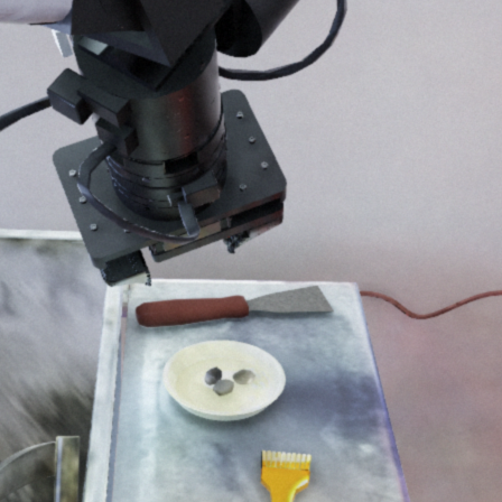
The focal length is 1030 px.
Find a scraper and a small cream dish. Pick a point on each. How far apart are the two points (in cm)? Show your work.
Scraper: pixel (192, 313), depth ≈ 77.8 cm
Small cream dish: pixel (267, 371), depth ≈ 73.0 cm
Gap across the image ≈ 6.9 cm
Depth gap = 77.8 − 73.0 = 4.8 cm
Total distance = √(gap across the image² + depth gap²) = √(6.9² + 4.8²) = 8.4 cm
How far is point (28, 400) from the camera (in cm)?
83.7
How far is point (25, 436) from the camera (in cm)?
85.6
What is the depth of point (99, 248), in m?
0.488
